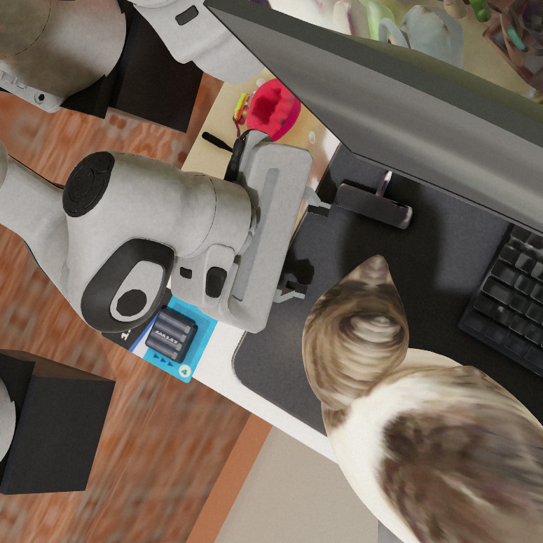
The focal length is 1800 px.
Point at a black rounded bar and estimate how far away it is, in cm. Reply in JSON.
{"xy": [390, 212], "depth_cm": 191.7}
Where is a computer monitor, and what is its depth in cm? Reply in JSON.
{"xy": [509, 153], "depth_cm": 141.9}
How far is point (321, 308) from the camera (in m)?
1.768
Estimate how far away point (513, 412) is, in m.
1.742
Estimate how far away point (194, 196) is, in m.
1.785
